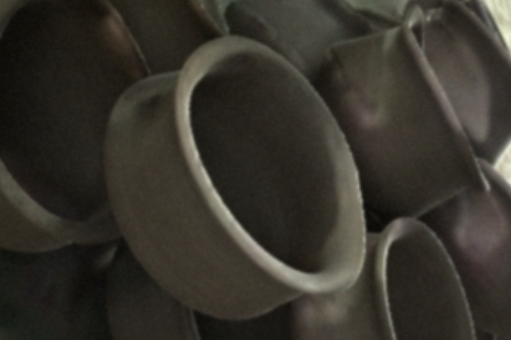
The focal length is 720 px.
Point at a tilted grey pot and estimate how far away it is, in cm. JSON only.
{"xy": [226, 199], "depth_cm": 56.8}
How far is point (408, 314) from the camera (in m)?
0.667
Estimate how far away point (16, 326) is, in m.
0.526
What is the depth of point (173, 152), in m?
0.428
